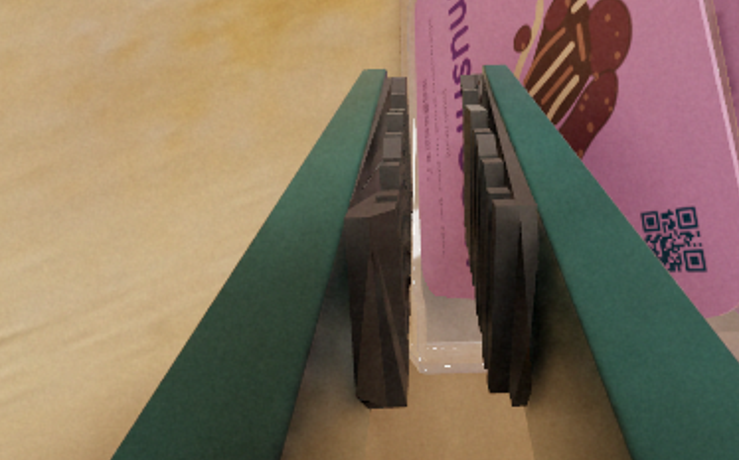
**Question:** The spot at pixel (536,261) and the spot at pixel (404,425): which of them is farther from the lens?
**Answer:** Looks like the spot at pixel (404,425).

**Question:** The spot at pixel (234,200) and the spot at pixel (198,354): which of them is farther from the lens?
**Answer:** Looks like the spot at pixel (234,200).

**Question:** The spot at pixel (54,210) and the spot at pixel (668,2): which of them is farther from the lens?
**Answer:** Looks like the spot at pixel (54,210).

